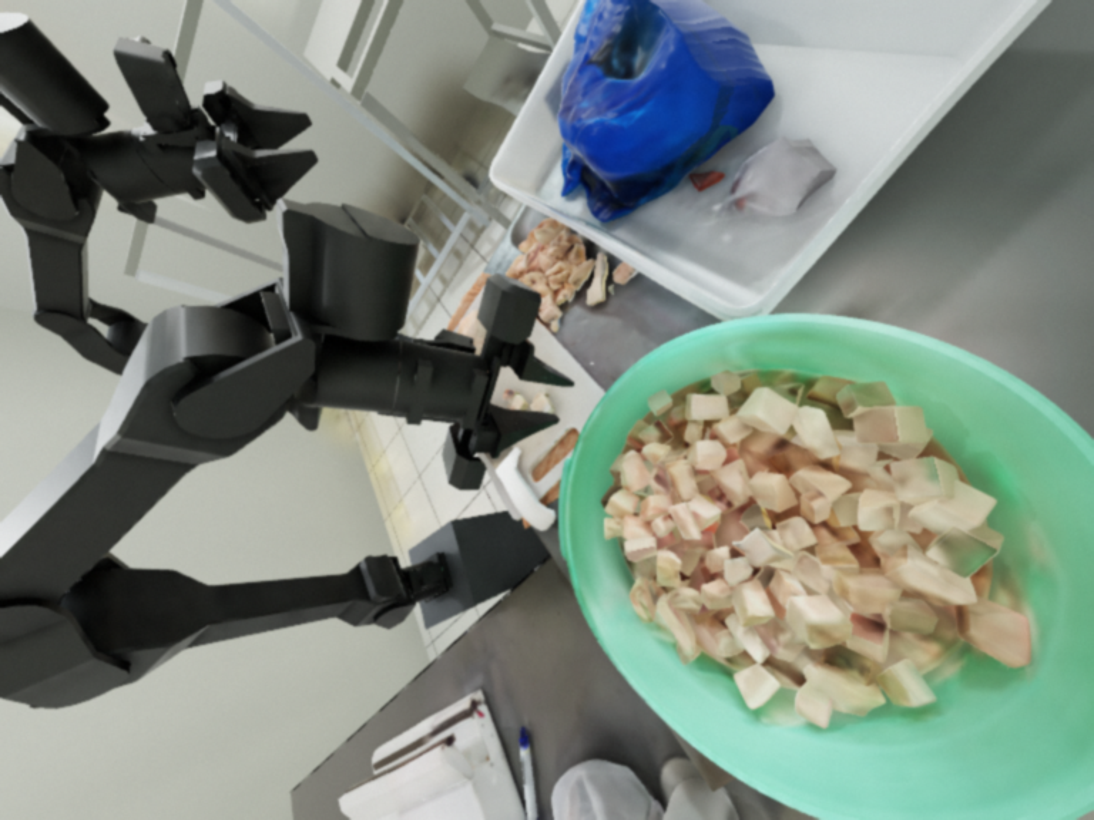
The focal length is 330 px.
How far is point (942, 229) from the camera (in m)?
0.276
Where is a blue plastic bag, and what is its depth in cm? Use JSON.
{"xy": [638, 103], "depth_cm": 33.8}
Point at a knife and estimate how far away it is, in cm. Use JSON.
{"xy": [510, 470], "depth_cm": 49.0}
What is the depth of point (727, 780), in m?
0.310
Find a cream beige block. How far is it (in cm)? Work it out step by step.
Position in the image: (808, 612)
Opposite edges: (799, 636), (834, 604)
Apparent span = sqrt((834 - 799)^2 + (636 - 604)^2) = 47 px
Physical span: about 3.1 cm
Depth = focal length * physical span / apparent span = 330 * 3.1 / 47 = 21.8 cm
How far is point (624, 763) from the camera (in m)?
0.421
